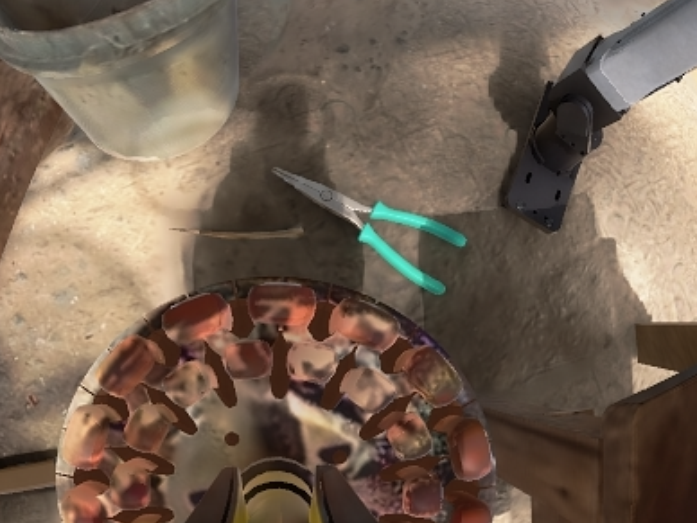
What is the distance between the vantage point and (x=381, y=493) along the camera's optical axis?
0.419ft

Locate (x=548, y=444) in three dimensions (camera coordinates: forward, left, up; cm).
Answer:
(23.1, -11.0, -10.2)

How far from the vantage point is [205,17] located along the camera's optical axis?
28.5 cm

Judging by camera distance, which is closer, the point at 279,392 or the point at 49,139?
the point at 279,392

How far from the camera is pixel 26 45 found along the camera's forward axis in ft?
0.792

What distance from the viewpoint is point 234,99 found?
47.8 cm

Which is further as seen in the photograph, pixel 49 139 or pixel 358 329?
pixel 49 139

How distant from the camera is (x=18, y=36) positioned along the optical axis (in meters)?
0.226

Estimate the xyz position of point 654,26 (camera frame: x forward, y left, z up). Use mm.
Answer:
(287, -248, 175)

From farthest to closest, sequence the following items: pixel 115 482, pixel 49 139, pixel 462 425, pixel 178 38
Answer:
pixel 49 139, pixel 178 38, pixel 462 425, pixel 115 482

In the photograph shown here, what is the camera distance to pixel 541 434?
24.1cm

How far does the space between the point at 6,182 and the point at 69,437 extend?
40.5 cm

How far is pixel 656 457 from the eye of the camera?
0.539 feet

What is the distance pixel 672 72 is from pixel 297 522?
1.338 ft

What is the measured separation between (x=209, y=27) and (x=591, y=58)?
1.097 feet

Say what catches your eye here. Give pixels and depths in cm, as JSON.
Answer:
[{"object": "grey plastic bucket", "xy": [79, 15], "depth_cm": 40.5}]

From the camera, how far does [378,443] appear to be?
13.2 centimetres

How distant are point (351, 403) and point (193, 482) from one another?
0.168 ft
